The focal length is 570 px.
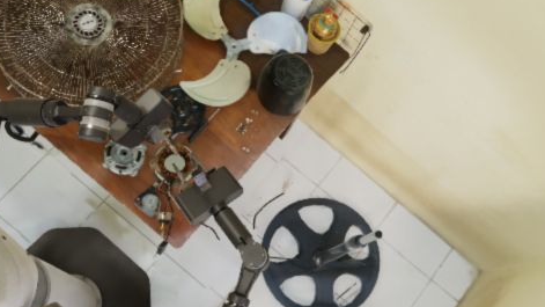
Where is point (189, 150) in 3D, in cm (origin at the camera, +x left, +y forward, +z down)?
(22.0, 151.6, -0.9)

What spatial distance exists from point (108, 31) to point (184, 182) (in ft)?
1.582

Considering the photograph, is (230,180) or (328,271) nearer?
(230,180)

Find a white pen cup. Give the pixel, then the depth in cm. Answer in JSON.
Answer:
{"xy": [292, 0], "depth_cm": 161.0}

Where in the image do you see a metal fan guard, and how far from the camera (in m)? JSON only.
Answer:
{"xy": [109, 26], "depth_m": 1.534}

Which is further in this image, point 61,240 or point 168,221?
point 61,240

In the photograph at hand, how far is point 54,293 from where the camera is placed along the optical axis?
134.1 cm

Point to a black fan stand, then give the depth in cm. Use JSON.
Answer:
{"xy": [319, 261], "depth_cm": 210.2}

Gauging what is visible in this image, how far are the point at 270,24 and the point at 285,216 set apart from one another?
85.7 centimetres

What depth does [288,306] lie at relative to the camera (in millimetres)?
2159

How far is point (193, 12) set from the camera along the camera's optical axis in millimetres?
1647

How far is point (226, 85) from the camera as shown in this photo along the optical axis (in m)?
1.597

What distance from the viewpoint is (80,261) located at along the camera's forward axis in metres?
2.079

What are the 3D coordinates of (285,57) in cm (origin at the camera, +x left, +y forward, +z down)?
(-3.4, 152.3, -25.4)

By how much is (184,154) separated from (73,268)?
87.3 centimetres

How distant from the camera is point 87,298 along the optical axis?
182.9cm

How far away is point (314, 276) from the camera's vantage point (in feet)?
7.227

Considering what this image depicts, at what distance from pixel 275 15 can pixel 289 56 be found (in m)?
0.219

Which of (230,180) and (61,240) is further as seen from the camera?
(61,240)

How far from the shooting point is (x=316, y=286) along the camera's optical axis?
7.195 ft
